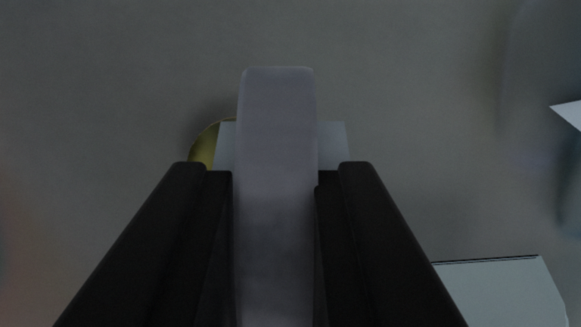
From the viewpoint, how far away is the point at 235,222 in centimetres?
6.7

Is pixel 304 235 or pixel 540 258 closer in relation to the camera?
pixel 304 235

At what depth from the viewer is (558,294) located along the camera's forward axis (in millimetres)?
205

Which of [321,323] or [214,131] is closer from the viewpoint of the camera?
[321,323]

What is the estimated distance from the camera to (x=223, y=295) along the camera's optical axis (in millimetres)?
63

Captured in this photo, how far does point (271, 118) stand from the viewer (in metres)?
0.070

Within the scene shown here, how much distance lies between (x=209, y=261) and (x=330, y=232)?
12 mm

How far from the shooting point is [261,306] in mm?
69

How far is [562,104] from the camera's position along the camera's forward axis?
25.6 centimetres

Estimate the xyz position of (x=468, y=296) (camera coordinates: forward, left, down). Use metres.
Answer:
(0.207, -0.060, 0.044)

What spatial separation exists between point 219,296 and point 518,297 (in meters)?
0.170

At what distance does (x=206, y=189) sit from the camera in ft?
0.217

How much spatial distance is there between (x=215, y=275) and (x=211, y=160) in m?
0.189

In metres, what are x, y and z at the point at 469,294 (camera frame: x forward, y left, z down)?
(0.208, -0.060, 0.044)

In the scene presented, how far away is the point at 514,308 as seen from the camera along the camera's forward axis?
0.201 meters

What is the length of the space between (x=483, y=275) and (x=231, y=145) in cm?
15.7

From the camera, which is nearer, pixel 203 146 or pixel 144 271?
pixel 144 271
